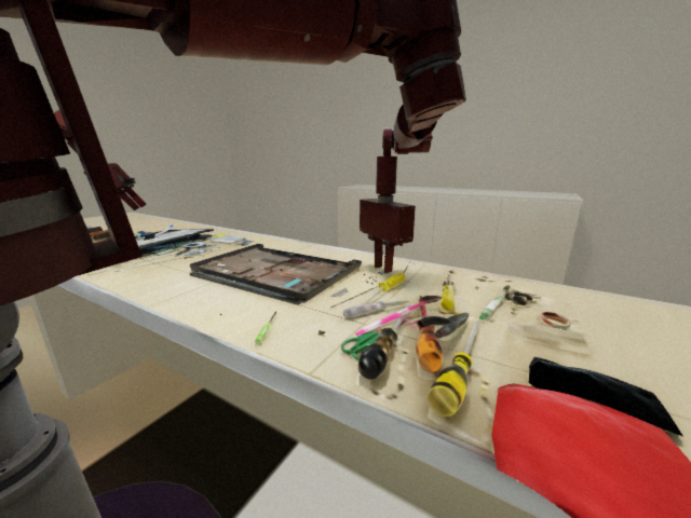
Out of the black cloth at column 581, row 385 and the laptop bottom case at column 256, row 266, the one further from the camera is the laptop bottom case.
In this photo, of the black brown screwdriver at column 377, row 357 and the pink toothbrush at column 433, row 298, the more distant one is the pink toothbrush.
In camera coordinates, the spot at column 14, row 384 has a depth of 43 cm.
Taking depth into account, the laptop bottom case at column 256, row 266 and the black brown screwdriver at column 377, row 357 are 52 cm apart.
